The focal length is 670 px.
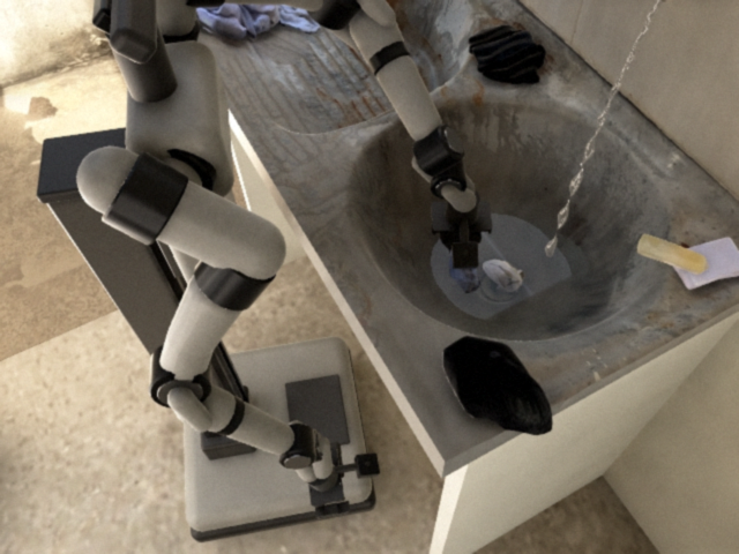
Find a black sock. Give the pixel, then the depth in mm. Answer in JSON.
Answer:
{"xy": [486, 57], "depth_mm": 1242}

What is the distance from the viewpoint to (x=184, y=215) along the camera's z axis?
777 millimetres

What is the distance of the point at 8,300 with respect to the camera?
2.25 meters

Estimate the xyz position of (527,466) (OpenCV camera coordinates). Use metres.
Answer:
(0.286, 0.344, 1.220)

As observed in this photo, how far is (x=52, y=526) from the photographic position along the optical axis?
1.85m

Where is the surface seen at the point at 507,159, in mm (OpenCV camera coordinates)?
(264, -224, 1287)

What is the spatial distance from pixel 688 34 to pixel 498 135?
374 mm

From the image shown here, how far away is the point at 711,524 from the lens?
1.48 metres

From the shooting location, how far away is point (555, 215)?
1278 mm

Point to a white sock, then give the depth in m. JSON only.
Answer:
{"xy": [507, 277], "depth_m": 1.219}

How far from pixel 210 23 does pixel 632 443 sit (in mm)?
1357

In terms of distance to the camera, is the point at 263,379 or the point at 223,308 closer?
the point at 223,308

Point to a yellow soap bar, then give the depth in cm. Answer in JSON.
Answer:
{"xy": [699, 264], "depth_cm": 96.4}

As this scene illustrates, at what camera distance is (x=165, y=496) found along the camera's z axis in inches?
74.28

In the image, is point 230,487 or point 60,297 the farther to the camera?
point 60,297

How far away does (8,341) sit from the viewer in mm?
2172

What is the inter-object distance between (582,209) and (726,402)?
451 millimetres

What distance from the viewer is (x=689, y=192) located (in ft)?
3.51

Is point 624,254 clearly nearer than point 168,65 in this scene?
No

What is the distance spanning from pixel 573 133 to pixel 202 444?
113.4cm
